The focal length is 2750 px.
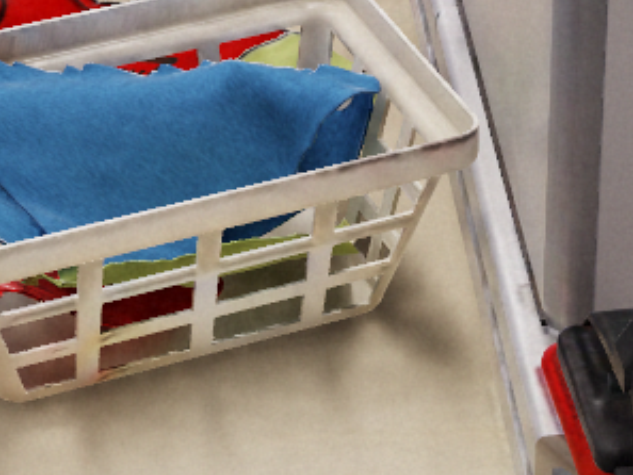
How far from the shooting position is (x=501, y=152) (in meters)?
0.72

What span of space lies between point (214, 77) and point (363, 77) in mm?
40

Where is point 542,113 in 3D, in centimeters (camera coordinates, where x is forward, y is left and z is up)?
(63.9, -5.3, 2.9)

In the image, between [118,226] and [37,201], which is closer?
[118,226]

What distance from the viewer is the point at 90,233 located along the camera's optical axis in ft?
2.16

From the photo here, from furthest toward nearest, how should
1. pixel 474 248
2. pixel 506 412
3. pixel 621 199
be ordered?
pixel 474 248 > pixel 506 412 > pixel 621 199

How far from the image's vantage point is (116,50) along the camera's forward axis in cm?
74.6

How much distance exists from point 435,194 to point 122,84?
0.10 m

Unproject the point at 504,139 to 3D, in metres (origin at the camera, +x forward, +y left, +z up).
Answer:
(0.711, -0.049, 0.025)

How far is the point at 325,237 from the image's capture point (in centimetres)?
69.9

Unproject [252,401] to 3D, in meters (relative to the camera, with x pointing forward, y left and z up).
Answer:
(0.703, 0.016, -0.042)

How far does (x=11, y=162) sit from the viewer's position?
712mm

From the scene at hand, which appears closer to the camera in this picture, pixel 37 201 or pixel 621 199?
pixel 621 199

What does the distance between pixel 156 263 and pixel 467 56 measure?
0.13 m

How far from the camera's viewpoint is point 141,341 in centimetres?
72.2

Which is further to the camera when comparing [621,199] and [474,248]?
[474,248]

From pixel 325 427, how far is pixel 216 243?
5.5 centimetres

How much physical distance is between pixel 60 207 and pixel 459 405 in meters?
0.12

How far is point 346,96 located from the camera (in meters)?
0.72

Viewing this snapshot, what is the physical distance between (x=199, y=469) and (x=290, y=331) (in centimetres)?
5.9

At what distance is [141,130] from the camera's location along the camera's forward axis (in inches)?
28.63

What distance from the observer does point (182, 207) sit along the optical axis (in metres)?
0.66

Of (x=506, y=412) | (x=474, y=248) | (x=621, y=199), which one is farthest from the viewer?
(x=474, y=248)
